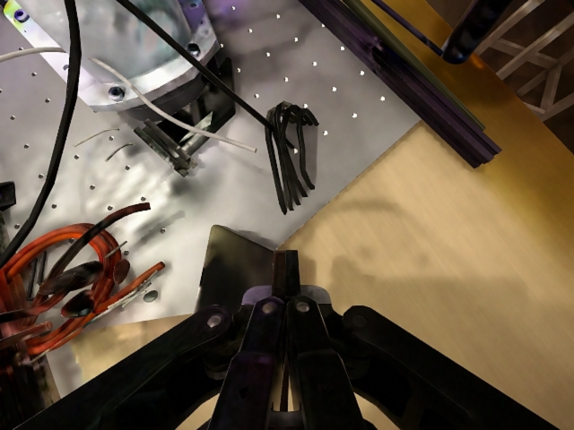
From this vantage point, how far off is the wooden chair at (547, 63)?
0.969m
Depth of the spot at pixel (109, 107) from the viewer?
0.207m
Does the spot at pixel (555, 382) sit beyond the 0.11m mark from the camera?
yes
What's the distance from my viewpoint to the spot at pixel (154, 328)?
0.220m
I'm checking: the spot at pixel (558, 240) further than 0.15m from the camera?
yes
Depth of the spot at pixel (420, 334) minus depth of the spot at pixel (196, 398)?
0.148m
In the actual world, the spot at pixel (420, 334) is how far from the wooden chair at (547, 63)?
1.471m
